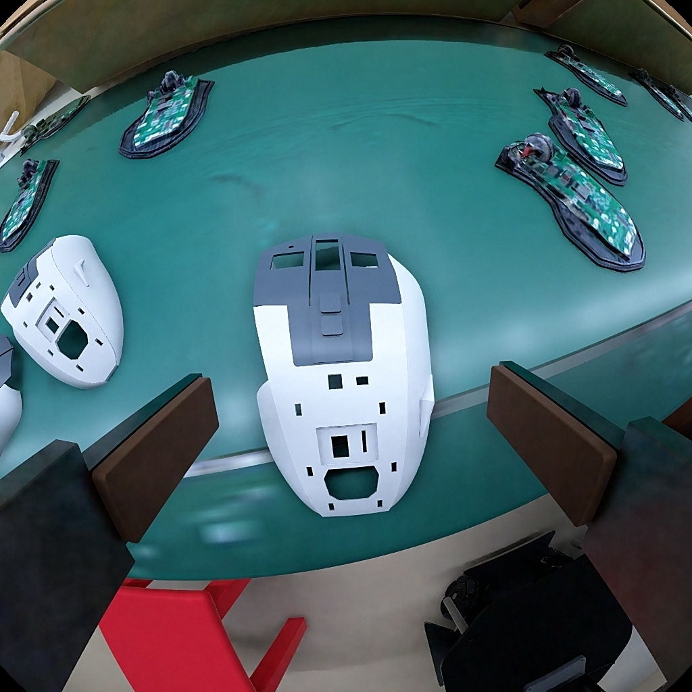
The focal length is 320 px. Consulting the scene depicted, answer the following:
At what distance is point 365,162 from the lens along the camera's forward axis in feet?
0.51

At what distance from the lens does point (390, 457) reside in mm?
97

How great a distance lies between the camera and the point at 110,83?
21.7 cm

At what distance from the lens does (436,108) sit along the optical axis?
0.563 ft

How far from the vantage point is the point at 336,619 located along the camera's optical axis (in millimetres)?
694

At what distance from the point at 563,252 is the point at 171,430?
186mm

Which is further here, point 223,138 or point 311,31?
point 311,31

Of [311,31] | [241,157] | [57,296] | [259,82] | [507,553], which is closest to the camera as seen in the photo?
[57,296]

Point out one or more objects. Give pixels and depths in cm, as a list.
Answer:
- white mouse shell (380,349): 9.5 cm

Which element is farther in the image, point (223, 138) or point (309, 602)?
point (309, 602)

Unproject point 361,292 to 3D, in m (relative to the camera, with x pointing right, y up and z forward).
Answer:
(0.005, 0.017, 0.103)

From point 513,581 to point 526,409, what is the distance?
894 millimetres

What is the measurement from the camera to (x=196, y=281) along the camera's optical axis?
0.14 m

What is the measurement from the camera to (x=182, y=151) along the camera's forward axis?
0.548 ft

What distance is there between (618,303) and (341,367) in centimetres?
15.9

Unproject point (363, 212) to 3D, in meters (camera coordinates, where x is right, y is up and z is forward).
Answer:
(0.009, 0.064, 0.147)

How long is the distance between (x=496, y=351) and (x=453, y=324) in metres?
0.02

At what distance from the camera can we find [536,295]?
0.14 metres
